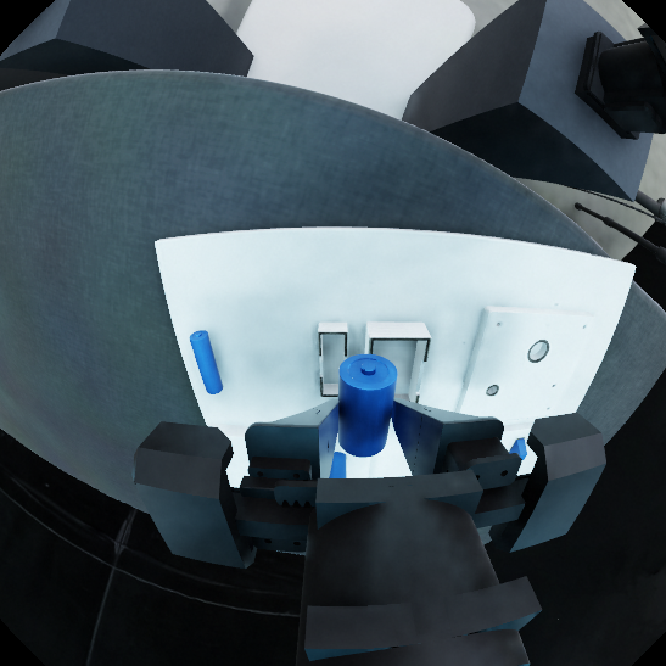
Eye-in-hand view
I need to know which of the spot at (66, 426) and the thin blue cylinder at pixel (206, 351) is farther from the camera. Reply in plain English.
Of the spot at (66, 426) and the thin blue cylinder at pixel (206, 351), the camera is farther from the spot at (66, 426).
What's the depth of the spot at (291, 473) in this frame? Reply in plain English.
The range from the camera to the spot at (291, 473) is 10.4 cm.
what's the real distance the spot at (66, 426) to the thin blue cylinder at pixel (206, 351)
Reply in plain English.
The thin blue cylinder at pixel (206, 351) lies at a distance from the spot at (66, 426) of about 32.4 cm.
Compute the depth of the thick blue cylinder at pixel (364, 420) in camera coordinates. Reply in plain English.
The estimated depth of the thick blue cylinder at pixel (364, 420) from the camera is 16.1 cm.
Which one's nearer, the spot at (398, 381) or the spot at (603, 202)? Reply in plain English.
Measured from the camera, the closer of the spot at (398, 381) and the spot at (603, 202) is the spot at (398, 381).
